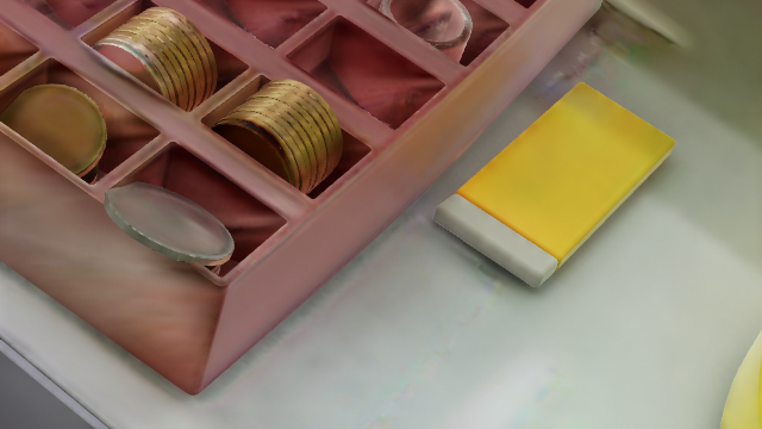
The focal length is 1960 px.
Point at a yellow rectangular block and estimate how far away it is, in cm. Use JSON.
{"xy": [512, 227], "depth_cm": 38.7}
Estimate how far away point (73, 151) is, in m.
0.34
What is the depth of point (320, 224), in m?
0.35
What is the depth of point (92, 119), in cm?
34.8
